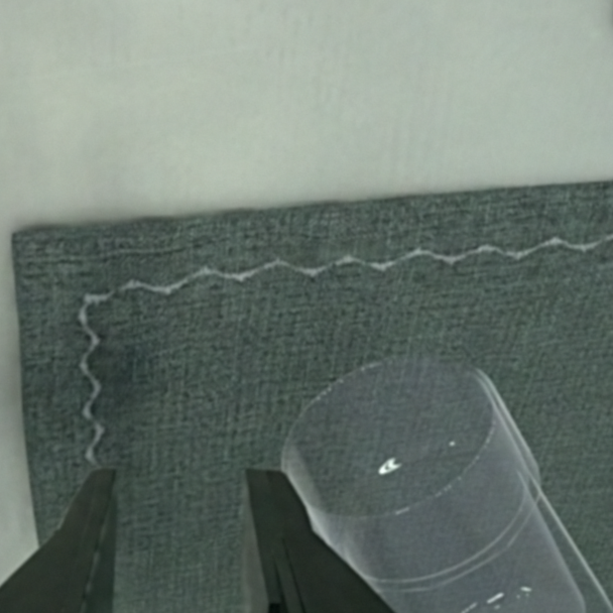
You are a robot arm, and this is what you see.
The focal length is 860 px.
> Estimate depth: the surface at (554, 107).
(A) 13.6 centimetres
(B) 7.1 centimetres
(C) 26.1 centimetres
(C)
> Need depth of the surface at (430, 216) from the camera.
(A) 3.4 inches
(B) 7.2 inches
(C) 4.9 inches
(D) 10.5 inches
(D)
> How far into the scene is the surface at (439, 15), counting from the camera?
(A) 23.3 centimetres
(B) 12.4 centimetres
(A)
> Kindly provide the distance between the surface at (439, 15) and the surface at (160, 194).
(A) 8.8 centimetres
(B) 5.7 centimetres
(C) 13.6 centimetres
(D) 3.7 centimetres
(A)
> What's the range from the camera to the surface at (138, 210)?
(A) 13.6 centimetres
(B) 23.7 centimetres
(B)
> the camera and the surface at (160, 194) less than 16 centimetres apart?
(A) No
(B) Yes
(A)
